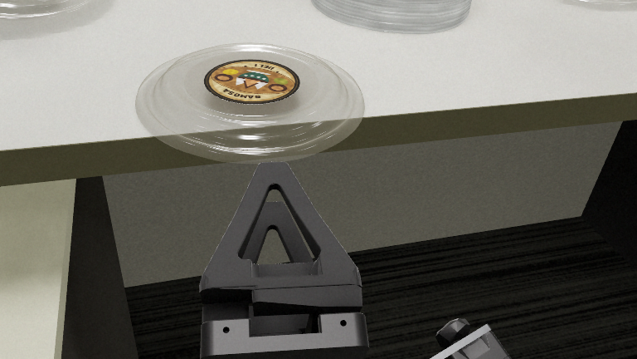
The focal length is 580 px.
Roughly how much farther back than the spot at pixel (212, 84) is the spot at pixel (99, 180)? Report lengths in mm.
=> 368 millimetres
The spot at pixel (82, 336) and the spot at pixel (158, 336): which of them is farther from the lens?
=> the spot at pixel (158, 336)
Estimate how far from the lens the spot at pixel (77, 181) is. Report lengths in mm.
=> 570 millimetres
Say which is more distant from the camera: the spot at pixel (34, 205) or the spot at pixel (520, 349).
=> the spot at pixel (520, 349)
